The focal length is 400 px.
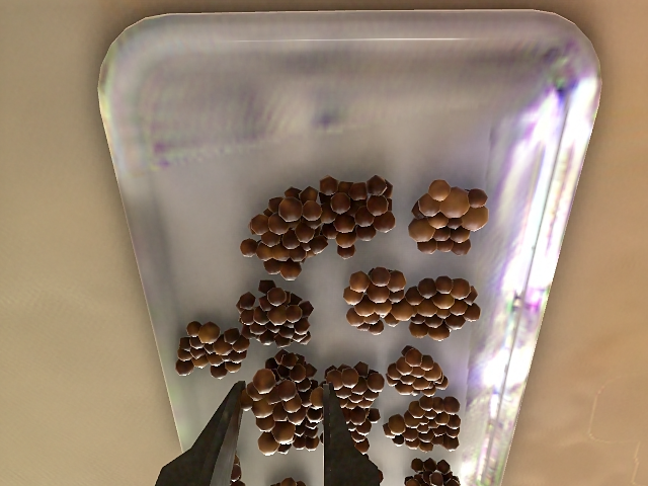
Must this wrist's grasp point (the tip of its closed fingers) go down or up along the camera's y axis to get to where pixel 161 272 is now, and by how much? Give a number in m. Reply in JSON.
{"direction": "up", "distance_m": 0.035}

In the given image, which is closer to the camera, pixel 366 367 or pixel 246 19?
pixel 246 19

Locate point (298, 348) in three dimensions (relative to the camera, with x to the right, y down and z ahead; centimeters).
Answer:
(-1.0, 4.1, 15.6)

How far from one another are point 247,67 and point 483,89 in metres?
0.069

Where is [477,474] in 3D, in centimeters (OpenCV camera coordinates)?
(7.2, 10.9, 18.6)

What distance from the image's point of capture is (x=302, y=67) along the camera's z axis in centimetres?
11.3

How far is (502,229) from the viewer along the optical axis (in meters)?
0.134

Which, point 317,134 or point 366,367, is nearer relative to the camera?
point 317,134

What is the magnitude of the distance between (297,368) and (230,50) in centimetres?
10.8

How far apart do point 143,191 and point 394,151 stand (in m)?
0.080

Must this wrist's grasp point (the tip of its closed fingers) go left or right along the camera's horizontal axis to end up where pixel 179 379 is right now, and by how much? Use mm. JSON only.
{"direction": "left", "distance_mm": 45}

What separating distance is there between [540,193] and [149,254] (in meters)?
0.131

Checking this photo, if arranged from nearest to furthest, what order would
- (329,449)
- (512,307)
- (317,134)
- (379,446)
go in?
1. (329,449)
2. (317,134)
3. (512,307)
4. (379,446)

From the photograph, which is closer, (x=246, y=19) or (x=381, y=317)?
(x=246, y=19)

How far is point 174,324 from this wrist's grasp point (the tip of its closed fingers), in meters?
0.051

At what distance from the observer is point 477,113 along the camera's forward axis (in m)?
0.119

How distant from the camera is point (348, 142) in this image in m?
0.122

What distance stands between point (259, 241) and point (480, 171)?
0.074 metres

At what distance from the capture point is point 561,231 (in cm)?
13.1

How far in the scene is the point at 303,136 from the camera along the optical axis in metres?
0.121

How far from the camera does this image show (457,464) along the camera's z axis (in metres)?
0.183

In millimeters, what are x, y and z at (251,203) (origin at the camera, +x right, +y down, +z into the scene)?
(-24, -13, 130)

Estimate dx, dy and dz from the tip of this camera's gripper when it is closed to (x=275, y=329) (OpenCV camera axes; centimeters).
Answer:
(-0.4, -1.6, 1.2)

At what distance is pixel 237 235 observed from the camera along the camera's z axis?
0.135 m

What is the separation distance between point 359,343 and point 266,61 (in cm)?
10.4

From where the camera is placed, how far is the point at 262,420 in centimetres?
12.2

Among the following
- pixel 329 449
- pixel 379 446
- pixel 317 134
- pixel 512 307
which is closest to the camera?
pixel 329 449
